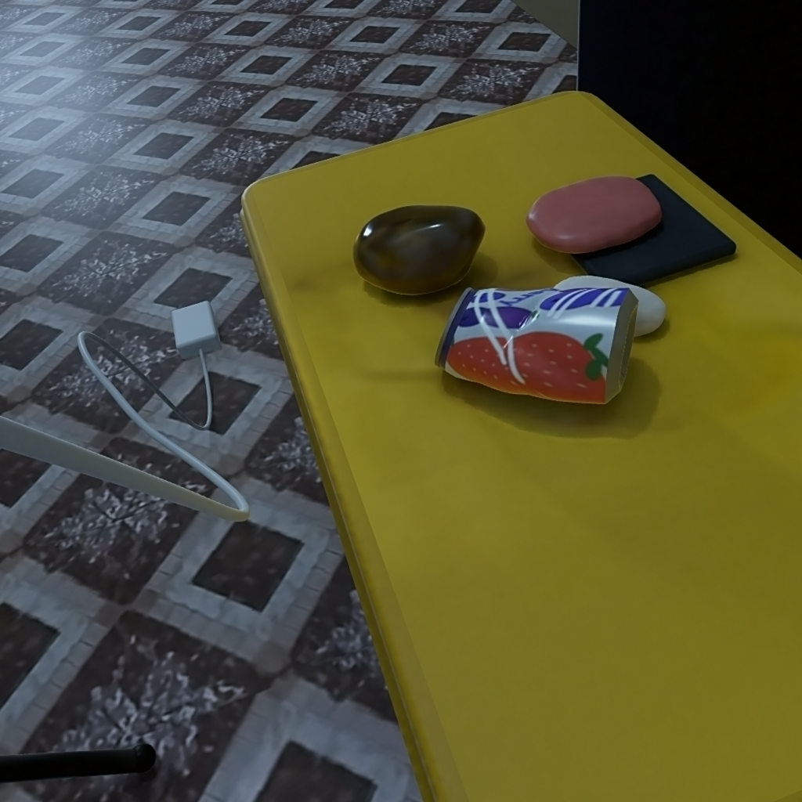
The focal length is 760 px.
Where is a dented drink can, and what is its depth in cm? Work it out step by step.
Position in the image: (525, 348)
Edge pixels: (442, 332), (631, 347)
Size in pixels = √((631 − 442)² + (347 − 332)²) = 190 px
True size ≈ 11.7 cm
Distance from the camera = focal length × true size / size in pixels = 760 × 11.7 / 190 = 46.8 cm
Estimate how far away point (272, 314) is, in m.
0.608
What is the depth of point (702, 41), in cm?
71.6
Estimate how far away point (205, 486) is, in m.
0.932
